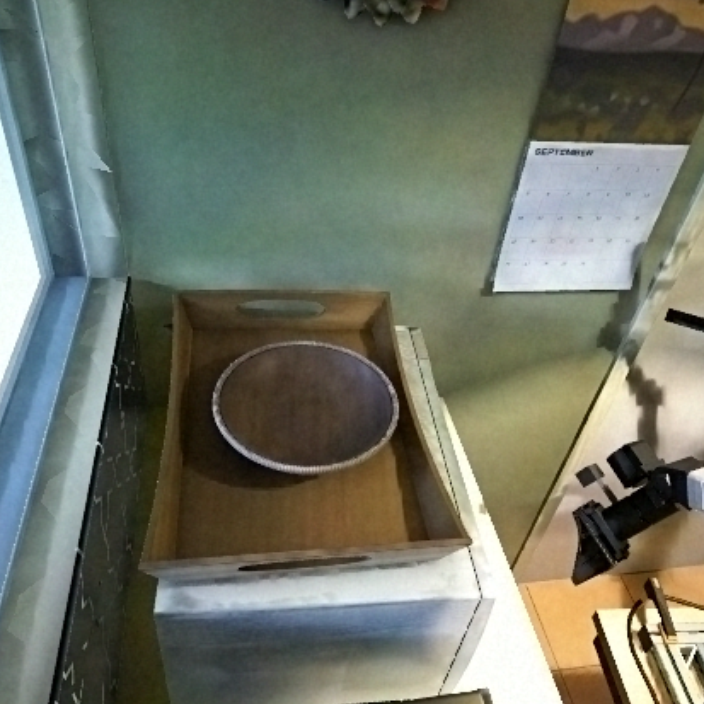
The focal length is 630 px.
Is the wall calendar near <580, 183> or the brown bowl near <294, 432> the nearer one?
brown bowl
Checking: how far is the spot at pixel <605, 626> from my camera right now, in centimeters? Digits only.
121.0
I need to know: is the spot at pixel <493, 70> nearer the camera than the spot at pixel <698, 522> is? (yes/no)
yes
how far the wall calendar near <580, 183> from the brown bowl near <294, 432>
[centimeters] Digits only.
68.2
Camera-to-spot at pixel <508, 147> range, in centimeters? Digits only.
105.7
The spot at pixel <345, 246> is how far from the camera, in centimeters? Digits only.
113.5
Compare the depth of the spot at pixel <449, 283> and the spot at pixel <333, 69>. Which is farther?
spot at pixel <449, 283>
